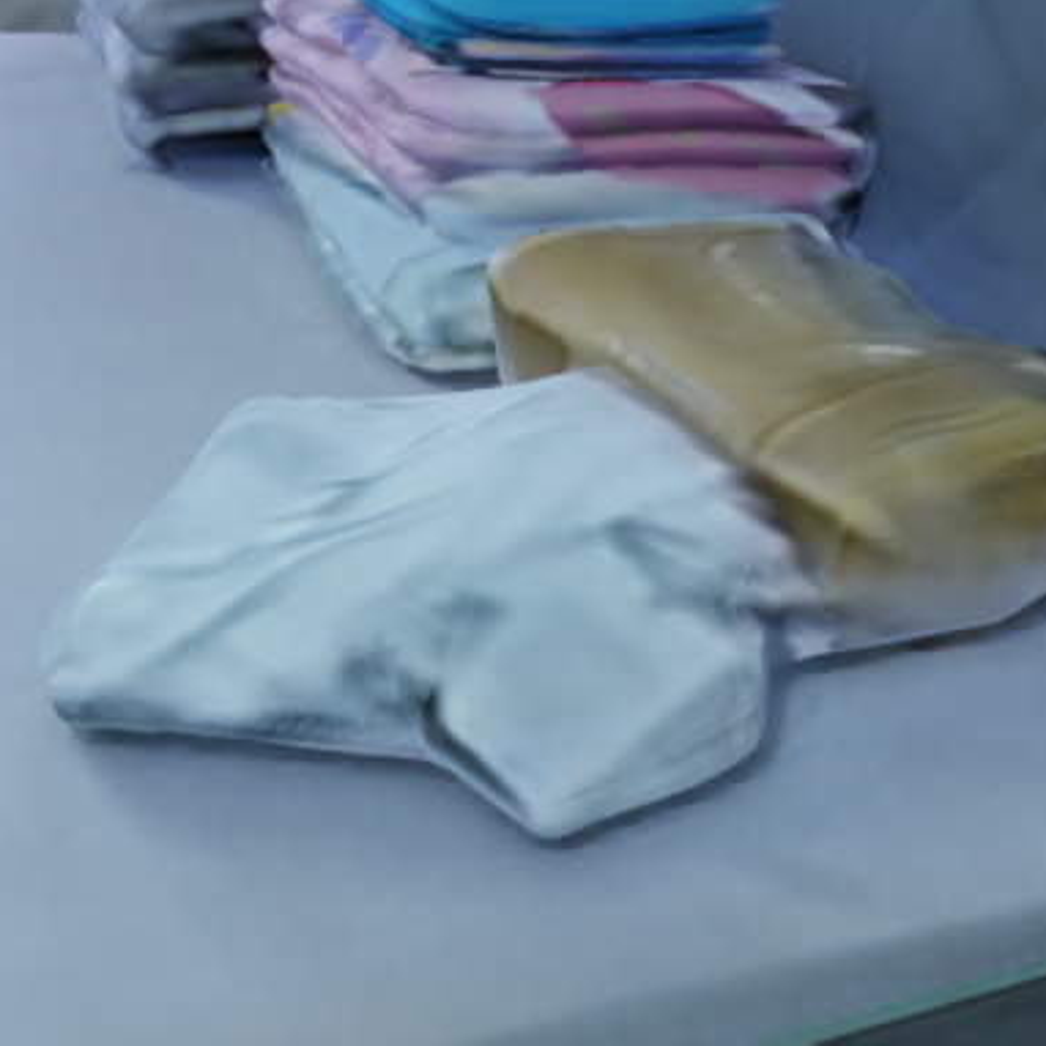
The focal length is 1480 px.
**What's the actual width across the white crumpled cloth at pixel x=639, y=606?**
About 0.269 m, judging by the image.

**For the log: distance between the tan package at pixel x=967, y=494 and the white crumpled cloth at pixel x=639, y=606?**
Roughly 0.156 m in a straight line.

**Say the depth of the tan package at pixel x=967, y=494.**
Looks like 0.629 m.

